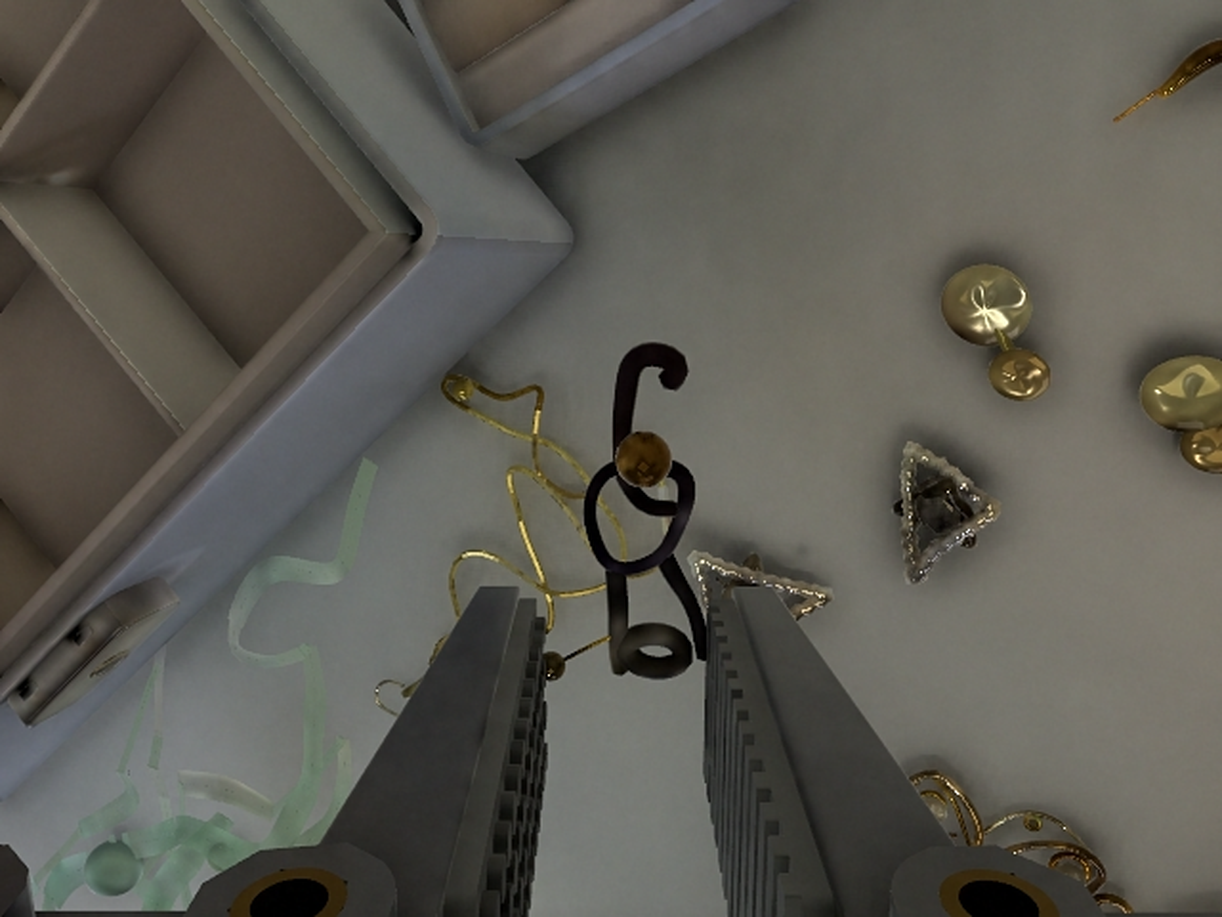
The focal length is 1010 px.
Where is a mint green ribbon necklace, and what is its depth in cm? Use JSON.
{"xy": [199, 841], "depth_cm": 24.8}
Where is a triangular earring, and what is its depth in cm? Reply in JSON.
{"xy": [942, 512], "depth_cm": 17.9}
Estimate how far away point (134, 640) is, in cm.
19.2
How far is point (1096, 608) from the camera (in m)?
0.184
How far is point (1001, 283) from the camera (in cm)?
17.3
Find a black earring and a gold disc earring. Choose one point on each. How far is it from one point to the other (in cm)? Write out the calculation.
Black earring: pixel (653, 465), depth ≈ 10.3 cm
Gold disc earring: pixel (972, 304), depth ≈ 17.6 cm
Difference in the image plane ≈ 6.5 cm
Depth difference = 17.6 - 10.3 = 7.3 cm
Total distance = √(difference in the image plane² + depth difference²) = √(6.5² + 7.3²) = 9.8 cm
